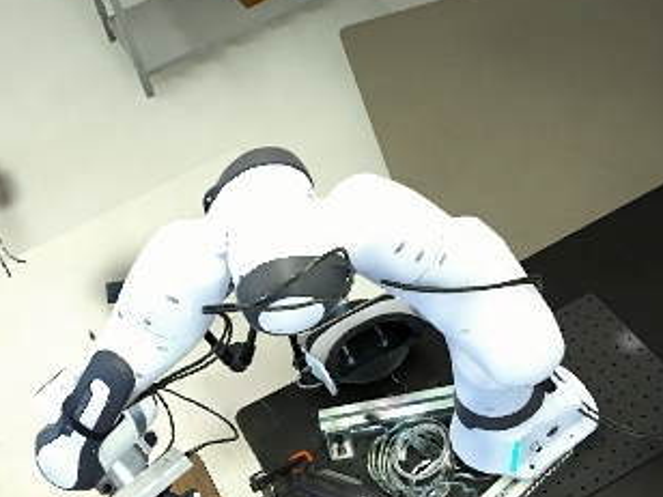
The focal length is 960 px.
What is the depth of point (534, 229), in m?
2.749
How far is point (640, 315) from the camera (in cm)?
161.4
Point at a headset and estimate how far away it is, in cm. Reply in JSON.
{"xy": [367, 323], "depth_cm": 154.1}
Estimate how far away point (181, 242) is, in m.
1.009
